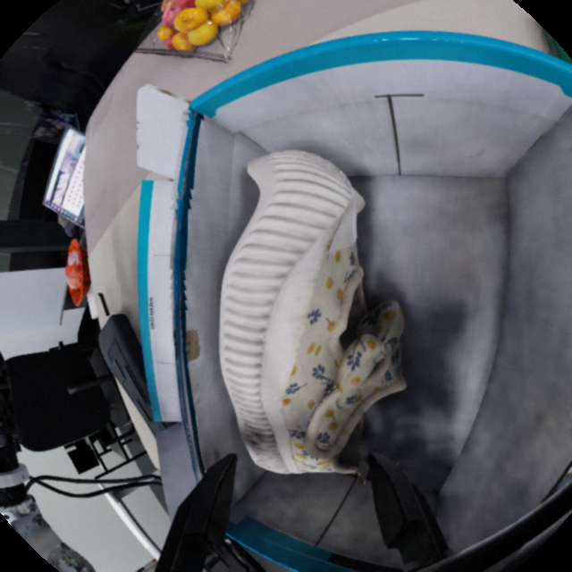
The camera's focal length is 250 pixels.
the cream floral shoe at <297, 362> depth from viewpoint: 0.08 meters.
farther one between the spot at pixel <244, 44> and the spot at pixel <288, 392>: The spot at pixel <244, 44>.
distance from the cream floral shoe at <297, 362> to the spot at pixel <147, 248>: 0.18 meters.
